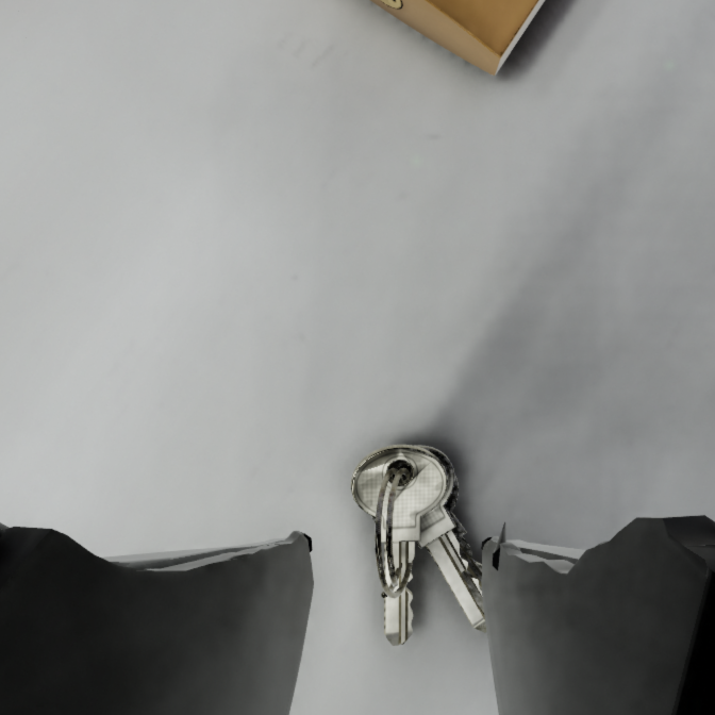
To aim directly at the point at [427, 171], the end effector must shift, in its own camera frame, up.
The gripper's remaining advance to be level with the silver keys is 0.3 in.
The point at [498, 262] lies roughly 2.4 in from the fingertips.
The forward offset of the point at [451, 484] from the gripper's fingertips along the gripper's axis is 1.0 in.
The point at [451, 484] lies to the gripper's right.
